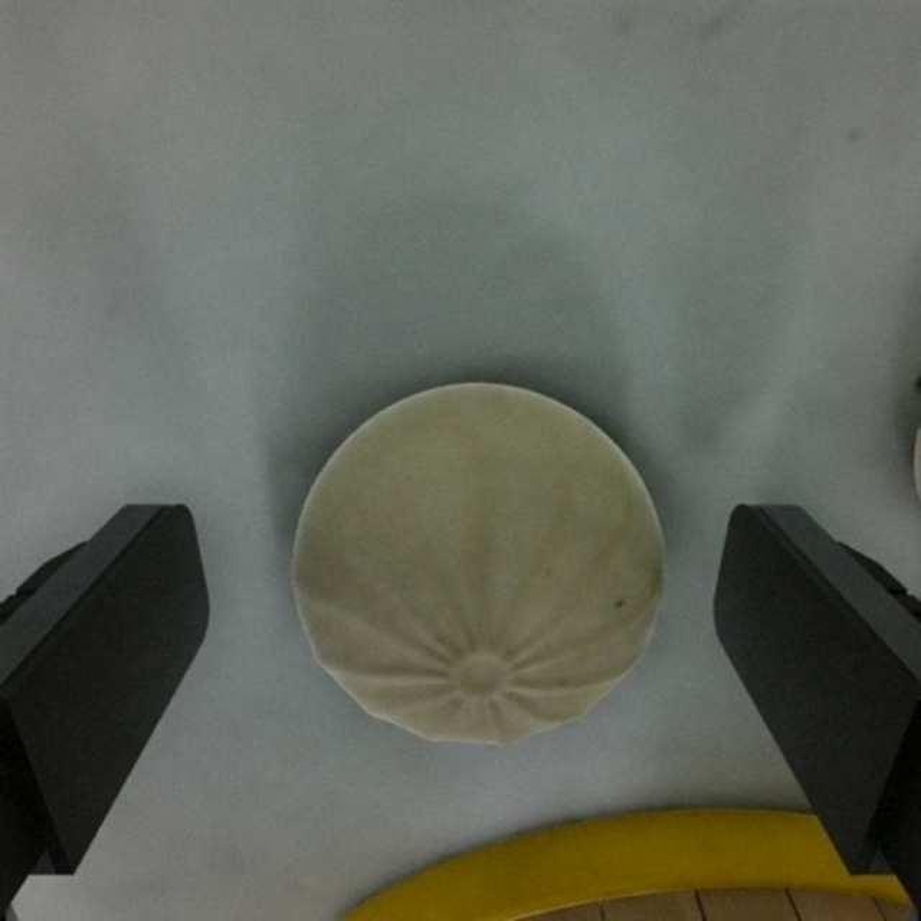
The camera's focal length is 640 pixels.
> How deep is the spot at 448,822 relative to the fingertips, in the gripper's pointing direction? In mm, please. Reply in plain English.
Estimated 16 millimeters.
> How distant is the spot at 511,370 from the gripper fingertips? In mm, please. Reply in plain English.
About 29 millimeters from the spot at 511,370.
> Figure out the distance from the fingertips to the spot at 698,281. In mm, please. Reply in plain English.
It measures 52 millimeters.
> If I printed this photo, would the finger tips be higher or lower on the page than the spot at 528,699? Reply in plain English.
The finger tips are higher in the photo.
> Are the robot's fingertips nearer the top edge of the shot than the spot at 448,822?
Yes.
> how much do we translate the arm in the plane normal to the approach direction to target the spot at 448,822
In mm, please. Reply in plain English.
That's 3 millimeters to the left and 78 millimeters down.
